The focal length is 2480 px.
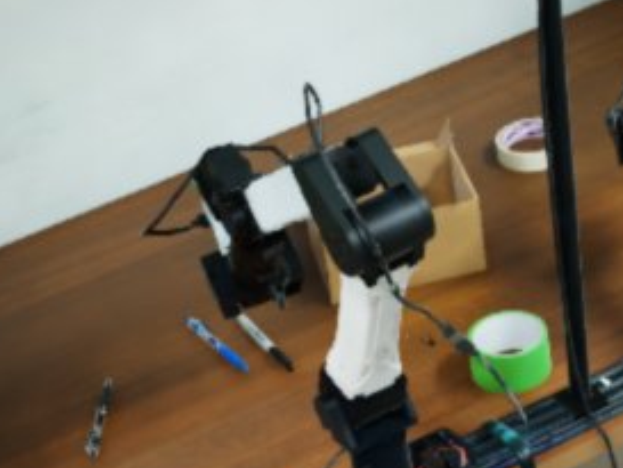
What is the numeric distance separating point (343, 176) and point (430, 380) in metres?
0.48

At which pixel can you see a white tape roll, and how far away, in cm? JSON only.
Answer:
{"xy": [537, 160], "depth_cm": 313.1}

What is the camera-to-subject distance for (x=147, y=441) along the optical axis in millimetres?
2783

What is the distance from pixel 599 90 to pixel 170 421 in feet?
2.71

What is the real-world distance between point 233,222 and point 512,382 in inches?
15.75

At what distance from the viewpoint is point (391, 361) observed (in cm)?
250.0

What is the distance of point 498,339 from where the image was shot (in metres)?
2.82

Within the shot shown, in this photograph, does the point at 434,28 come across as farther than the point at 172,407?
Yes

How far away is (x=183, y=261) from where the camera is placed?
10.119 ft

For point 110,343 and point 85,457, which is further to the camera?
point 110,343

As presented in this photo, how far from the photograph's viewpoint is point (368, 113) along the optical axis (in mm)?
3324

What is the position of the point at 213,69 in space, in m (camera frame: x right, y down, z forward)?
(-0.127, -0.213, 3.221)

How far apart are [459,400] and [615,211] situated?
0.41 metres

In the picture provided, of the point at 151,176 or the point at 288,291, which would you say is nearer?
the point at 288,291

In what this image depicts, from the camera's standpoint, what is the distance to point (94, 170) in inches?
125.87

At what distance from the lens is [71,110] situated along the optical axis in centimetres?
314.3

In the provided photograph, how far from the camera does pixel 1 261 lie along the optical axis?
10.324 feet

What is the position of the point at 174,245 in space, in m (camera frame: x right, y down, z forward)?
(-0.172, 0.014, 3.118)
